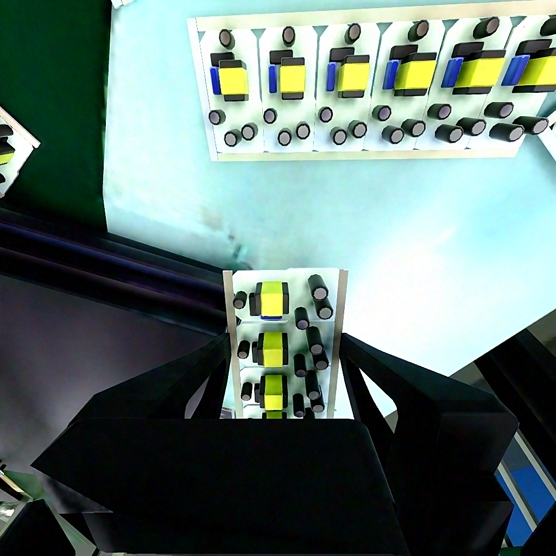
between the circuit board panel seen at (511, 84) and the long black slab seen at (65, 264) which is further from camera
The long black slab.
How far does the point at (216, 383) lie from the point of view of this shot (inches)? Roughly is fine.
5 inches.
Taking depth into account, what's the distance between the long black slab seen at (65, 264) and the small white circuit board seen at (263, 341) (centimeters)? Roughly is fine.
15 centimeters.
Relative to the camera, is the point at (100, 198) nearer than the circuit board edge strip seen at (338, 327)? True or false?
False.
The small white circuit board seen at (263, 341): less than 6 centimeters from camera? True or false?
False.
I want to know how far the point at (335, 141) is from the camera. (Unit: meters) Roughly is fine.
0.13 meters.
